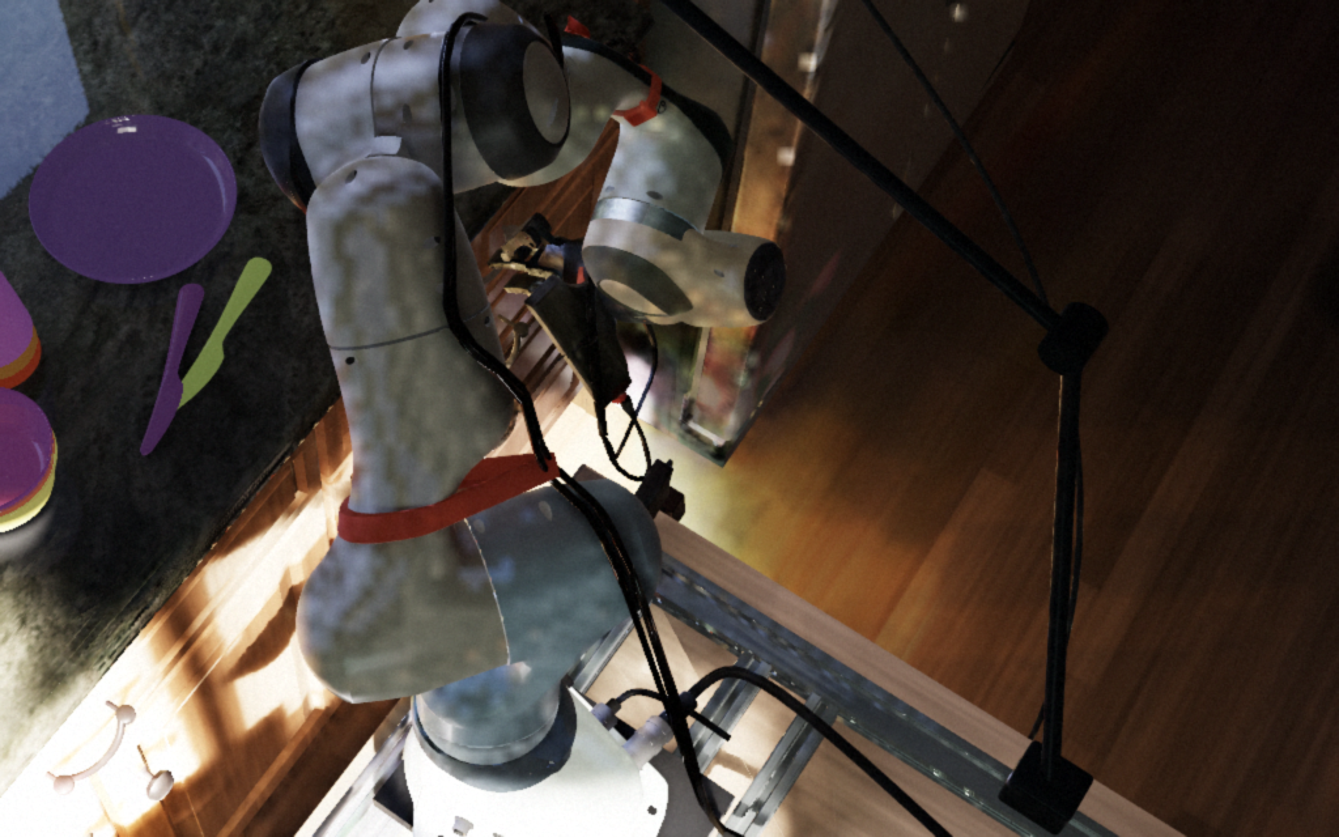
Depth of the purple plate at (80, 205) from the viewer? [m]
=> 1.79
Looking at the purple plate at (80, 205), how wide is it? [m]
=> 0.19
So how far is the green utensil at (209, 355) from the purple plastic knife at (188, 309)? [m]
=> 0.05
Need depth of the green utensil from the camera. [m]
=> 1.72
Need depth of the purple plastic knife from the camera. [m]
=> 1.74
